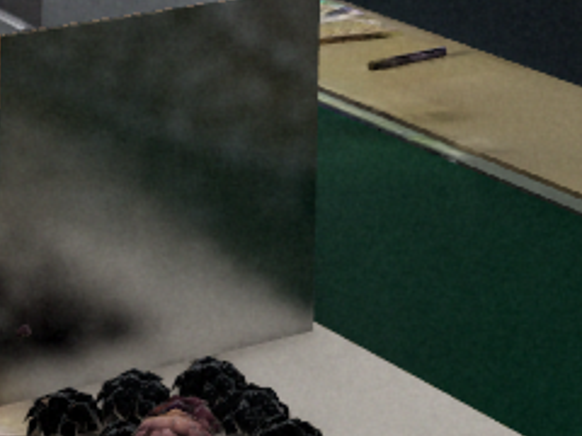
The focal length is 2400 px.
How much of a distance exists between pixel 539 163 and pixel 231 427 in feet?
2.515

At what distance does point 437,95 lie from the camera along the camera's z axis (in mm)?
2727

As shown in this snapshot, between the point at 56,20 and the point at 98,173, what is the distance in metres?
0.126

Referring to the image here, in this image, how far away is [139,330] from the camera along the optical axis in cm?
193.9

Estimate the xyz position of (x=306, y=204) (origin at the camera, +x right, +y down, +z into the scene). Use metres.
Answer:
(0.013, -0.011, 2.004)

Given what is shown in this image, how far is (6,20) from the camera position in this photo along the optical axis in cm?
182.0

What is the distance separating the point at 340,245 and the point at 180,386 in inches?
16.60

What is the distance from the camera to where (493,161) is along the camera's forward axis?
8.252 ft

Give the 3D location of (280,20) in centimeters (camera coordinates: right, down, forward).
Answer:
(-0.9, -15.9, 193.7)

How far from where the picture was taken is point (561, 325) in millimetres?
2093

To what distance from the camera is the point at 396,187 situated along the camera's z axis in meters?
2.442

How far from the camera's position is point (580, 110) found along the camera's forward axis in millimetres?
2686

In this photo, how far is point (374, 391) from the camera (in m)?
1.929

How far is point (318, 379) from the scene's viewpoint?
195.0cm

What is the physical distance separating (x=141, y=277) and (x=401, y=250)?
1.337 ft

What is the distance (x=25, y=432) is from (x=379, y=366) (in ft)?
1.017

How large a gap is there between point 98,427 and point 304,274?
0.278 metres

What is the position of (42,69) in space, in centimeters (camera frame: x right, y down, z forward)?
(-18.7, -11.2, 181.4)
